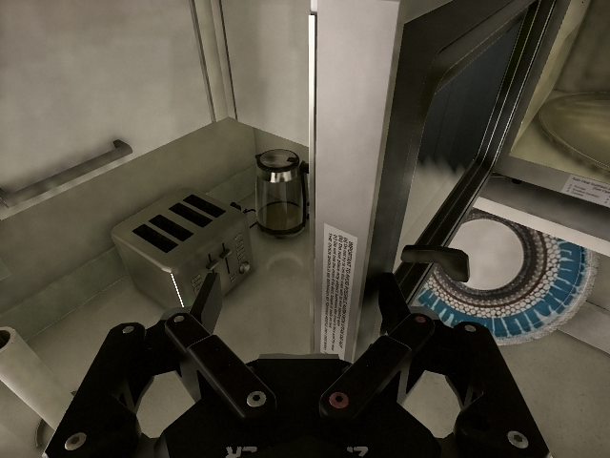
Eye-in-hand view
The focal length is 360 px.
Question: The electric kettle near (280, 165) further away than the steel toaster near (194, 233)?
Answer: yes

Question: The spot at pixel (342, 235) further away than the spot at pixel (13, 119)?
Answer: no

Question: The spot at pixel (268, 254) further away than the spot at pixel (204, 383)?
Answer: yes

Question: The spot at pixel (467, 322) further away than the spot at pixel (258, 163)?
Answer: no

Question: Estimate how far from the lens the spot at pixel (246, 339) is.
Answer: The distance between the camera and the spot at pixel (246, 339) comes out to 91.2 cm.

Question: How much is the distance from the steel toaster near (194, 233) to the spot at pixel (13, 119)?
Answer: distance from the steel toaster near (194, 233) to the spot at pixel (13, 119) is roughly 48.7 cm

